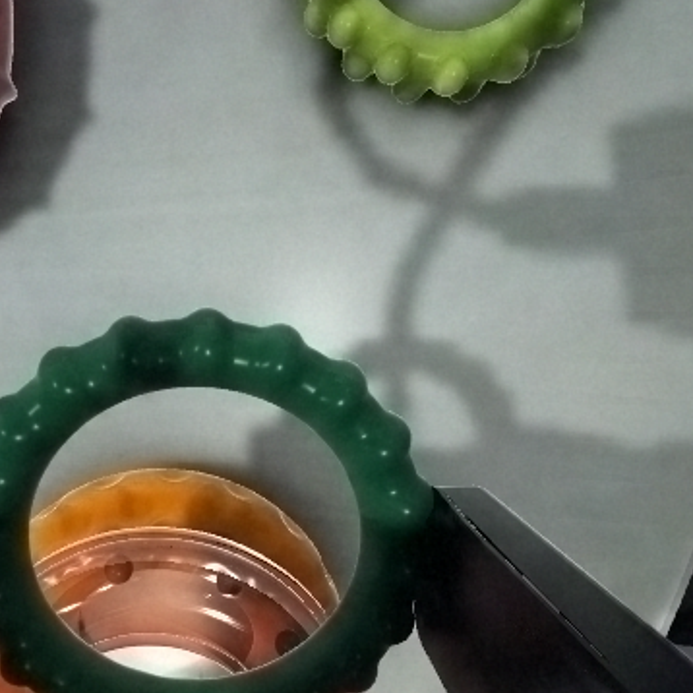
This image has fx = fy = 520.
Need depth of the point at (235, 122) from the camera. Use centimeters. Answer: 11.6
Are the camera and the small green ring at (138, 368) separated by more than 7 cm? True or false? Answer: false
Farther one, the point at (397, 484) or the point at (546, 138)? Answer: point at (546, 138)
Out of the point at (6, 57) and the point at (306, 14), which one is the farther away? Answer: point at (306, 14)
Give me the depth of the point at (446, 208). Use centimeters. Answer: 13.0
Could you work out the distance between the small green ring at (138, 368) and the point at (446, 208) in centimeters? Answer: 9.5
